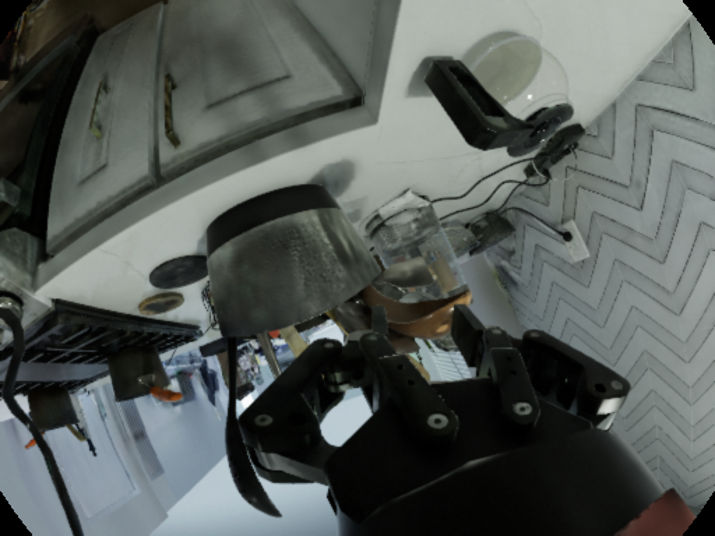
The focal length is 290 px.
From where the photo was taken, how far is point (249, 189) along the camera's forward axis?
30.4 cm

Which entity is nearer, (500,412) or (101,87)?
(500,412)

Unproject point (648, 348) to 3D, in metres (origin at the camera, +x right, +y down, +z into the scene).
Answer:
(0.845, 0.233, 0.513)

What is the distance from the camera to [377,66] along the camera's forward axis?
0.228 metres

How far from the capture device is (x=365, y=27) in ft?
0.768

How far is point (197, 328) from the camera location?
74.3cm

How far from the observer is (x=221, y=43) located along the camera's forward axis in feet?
1.164

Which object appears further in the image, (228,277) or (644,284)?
(644,284)

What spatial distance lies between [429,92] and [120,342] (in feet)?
2.404

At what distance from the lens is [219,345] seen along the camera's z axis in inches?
49.73

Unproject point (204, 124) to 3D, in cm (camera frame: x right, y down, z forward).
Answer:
(-19.6, -18.3, 30.5)

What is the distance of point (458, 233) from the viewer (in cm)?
82.7

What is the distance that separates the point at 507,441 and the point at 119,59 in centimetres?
80.1

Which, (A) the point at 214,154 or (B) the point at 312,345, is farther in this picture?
(A) the point at 214,154

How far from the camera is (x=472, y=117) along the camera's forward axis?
0.193m

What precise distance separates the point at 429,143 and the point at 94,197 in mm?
477

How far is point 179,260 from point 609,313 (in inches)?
42.67
